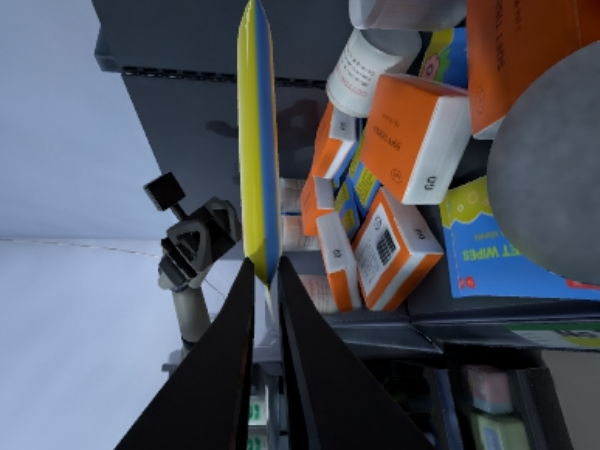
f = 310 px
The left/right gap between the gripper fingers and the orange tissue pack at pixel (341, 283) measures 0.098 m right.
